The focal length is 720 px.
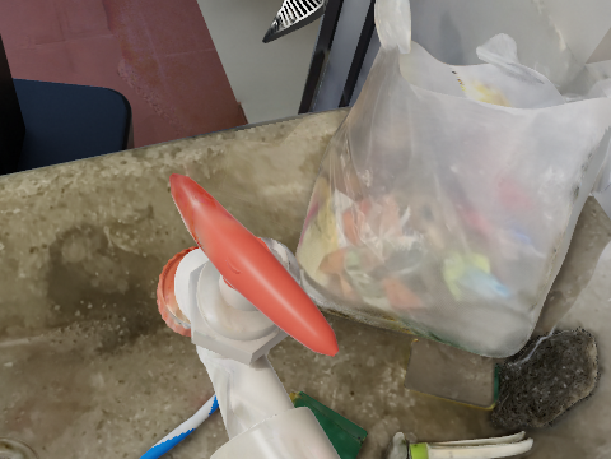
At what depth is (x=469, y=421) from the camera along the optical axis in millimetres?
806

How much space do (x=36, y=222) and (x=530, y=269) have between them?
499 mm

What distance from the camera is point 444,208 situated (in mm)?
675

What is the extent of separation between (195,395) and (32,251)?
22.8cm

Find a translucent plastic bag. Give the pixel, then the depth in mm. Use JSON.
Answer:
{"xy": [460, 191], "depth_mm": 667}

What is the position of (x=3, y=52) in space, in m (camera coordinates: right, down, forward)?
(-0.564, -0.329, 1.341)

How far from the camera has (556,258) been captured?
71.6 centimetres

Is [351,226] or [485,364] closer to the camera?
[351,226]

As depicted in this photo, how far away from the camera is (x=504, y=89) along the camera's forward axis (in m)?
0.80

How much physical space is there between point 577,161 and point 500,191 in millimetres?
85

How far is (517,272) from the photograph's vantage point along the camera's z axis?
0.71 meters

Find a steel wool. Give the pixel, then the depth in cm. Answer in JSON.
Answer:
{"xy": [525, 386], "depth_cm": 78.1}

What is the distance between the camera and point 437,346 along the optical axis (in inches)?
33.20

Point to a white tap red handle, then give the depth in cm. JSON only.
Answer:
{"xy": [239, 272], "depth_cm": 18.2}

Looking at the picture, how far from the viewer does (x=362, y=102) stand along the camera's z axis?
716mm

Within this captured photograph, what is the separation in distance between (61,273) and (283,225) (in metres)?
0.25

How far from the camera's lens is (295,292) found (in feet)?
0.59

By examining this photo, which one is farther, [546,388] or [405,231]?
[546,388]

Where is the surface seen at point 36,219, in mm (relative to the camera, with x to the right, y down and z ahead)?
(-275, -10, 735)

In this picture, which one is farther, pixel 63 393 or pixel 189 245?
pixel 189 245
